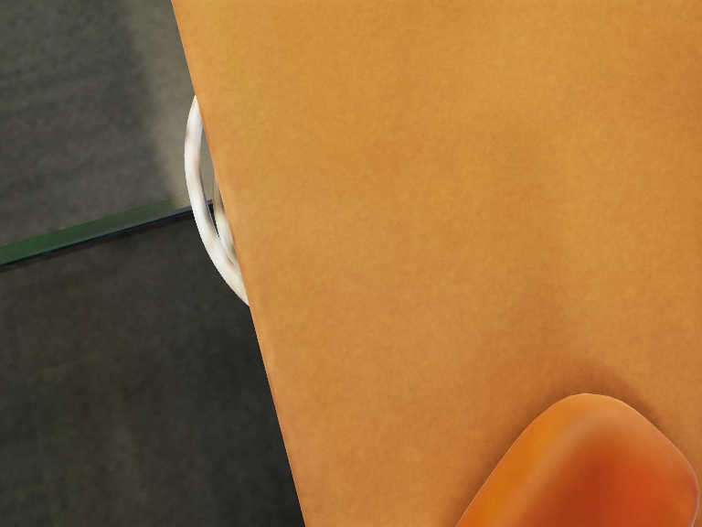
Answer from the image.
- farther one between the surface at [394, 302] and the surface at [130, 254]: the surface at [130, 254]
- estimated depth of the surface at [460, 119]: 0.20 m
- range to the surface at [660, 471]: 0.15 m
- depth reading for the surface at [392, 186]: 0.20 m
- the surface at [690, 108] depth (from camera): 0.20 m
